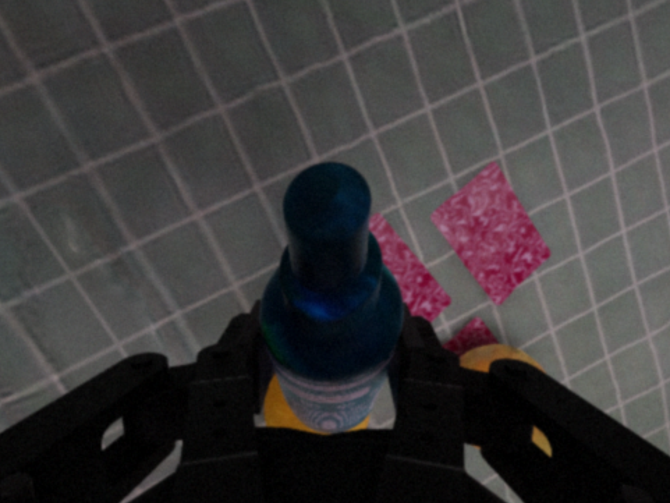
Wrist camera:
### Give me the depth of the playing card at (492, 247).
30.9cm

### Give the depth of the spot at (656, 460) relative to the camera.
7.8cm

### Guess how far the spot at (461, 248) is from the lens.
30.2cm

